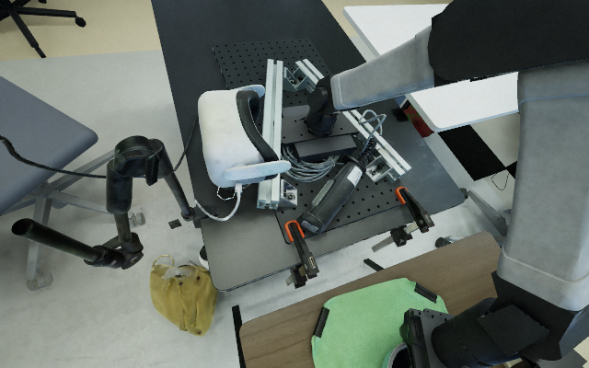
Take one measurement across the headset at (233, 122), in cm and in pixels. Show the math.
Physical size ≈ 16.1 cm
Endpoints: (222, 90), (254, 182)
Apparent size = √((254 − 222)² + (182 − 90)²) = 97 px
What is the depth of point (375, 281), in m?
0.496
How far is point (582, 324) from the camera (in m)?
0.201
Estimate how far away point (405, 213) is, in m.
0.539
